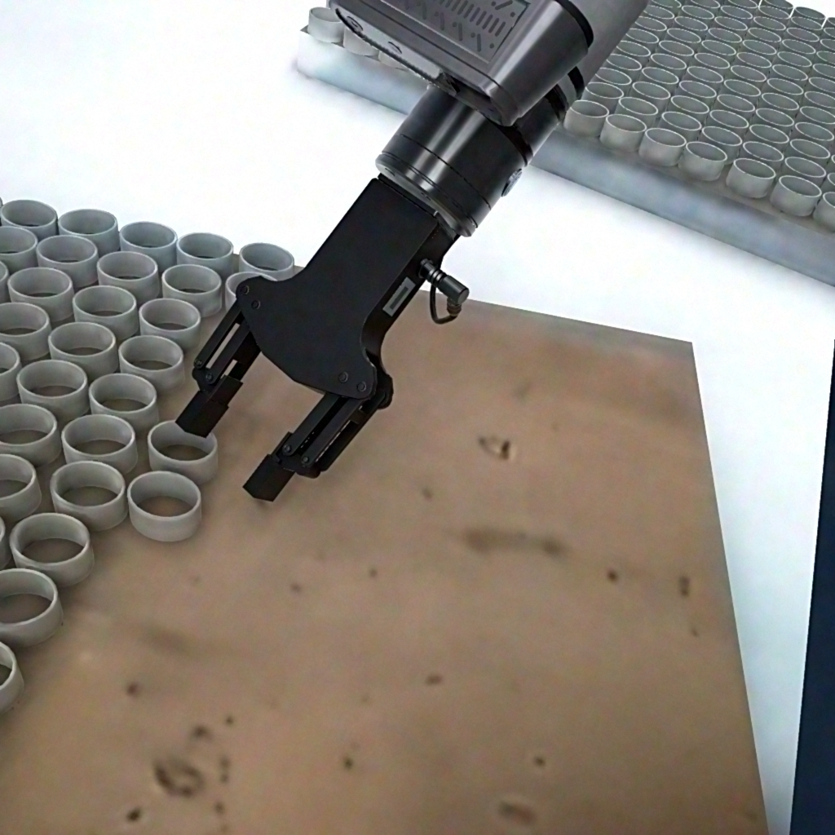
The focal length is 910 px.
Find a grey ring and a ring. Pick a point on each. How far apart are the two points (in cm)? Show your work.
Grey ring: at (168, 483), depth ≈ 43.9 cm
Ring: at (33, 635), depth ≈ 37.9 cm
Offset across the image ≈ 7.2 cm
Depth offset = 43.9 - 37.9 = 6.0 cm
Distance = √(offset across the image² + depth offset²) = √(7.2² + 6.0²) = 9.4 cm
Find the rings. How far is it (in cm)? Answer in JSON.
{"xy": [38, 313], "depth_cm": 49.9}
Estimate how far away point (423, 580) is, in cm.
43.6
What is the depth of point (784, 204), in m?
0.719
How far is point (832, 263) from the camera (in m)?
0.719
